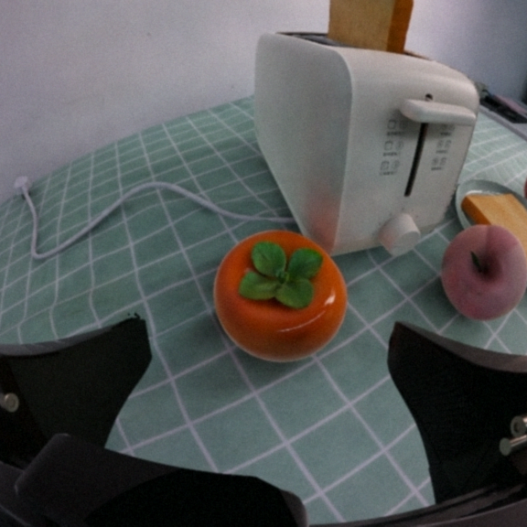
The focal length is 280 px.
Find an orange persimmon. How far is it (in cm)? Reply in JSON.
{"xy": [274, 312], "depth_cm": 14.2}
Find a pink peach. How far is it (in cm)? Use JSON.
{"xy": [476, 262], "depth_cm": 16.5}
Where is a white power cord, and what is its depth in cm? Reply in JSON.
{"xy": [23, 185], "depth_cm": 28.3}
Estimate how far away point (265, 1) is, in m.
0.36
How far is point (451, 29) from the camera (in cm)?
60.4
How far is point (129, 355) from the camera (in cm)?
8.8
